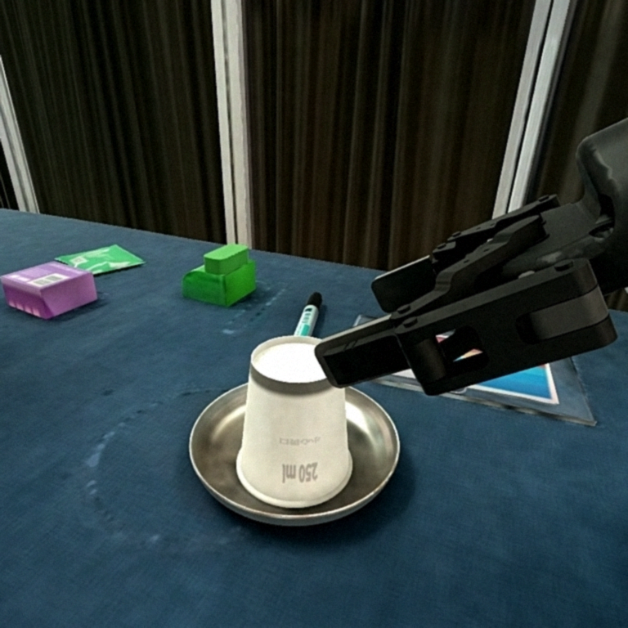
**Can you tell me whether the green toy block at (226, 278) or the white cup at (304, 439) is closer to the camera?**
white cup

**Depth of the green packet at (87, 259) from the viewer in centimetres? Number only.**
62.7

**How far is the purple box at (44, 281) from where the picture was taken in centimetres? Number only.**
47.9

**How far away from the viewer does the point at (278, 531) sit in centimetres? Number only.**
25.3

**the depth at the white marker at (311, 311) in centimetres? Number only.**
47.8

**Next, the distance between the white marker at (311, 311) and the metal plate at (379, 455). Answer in centimetres. Number only.**
20.5

**What is the distance between the camera and the metal plate at (379, 455) in centimetres? Number only.**
30.4

